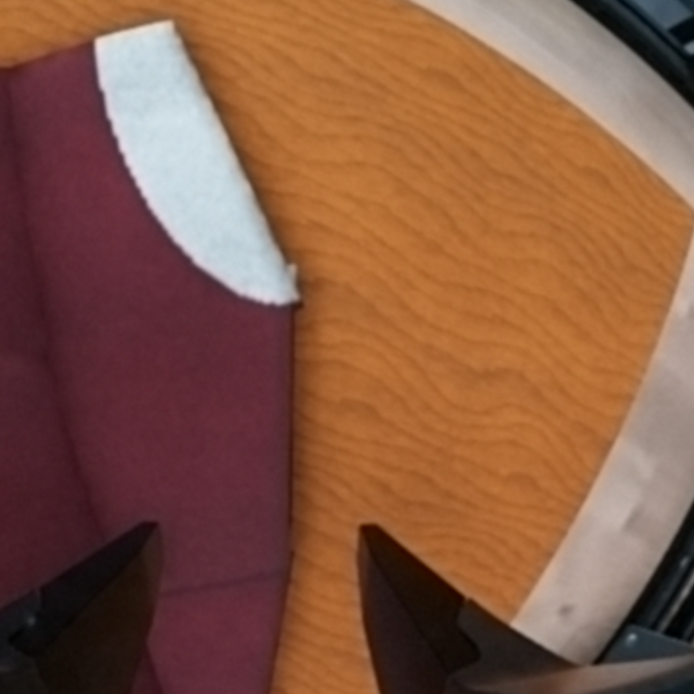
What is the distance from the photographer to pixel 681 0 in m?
1.107

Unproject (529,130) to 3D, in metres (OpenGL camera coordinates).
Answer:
(0.062, 0.072, -0.158)

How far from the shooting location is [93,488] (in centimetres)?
13.1

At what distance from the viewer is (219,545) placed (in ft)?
0.462

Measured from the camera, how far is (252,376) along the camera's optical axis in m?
0.139

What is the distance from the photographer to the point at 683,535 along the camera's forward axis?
282 millimetres

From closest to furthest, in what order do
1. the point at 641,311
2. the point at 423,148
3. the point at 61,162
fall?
1. the point at 61,162
2. the point at 423,148
3. the point at 641,311

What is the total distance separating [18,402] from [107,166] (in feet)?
0.222

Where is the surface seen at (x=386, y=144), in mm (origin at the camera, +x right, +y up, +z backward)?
(13, 61, -150)

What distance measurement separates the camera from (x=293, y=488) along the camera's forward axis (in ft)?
0.502

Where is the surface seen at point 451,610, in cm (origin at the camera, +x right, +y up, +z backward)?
(1.6, -3.7, -6.7)

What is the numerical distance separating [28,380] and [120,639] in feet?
0.257

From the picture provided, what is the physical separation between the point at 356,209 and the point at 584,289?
83mm

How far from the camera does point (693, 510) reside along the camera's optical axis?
0.284 meters

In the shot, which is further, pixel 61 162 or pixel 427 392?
pixel 427 392

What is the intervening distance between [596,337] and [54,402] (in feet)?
0.566

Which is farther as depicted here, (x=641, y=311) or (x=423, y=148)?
(x=641, y=311)

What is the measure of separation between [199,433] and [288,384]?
0.091 ft

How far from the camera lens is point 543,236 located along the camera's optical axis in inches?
6.37

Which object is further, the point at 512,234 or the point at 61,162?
the point at 512,234

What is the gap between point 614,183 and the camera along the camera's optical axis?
0.166m

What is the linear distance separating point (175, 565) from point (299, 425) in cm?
5.6

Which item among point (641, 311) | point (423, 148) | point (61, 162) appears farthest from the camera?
point (641, 311)
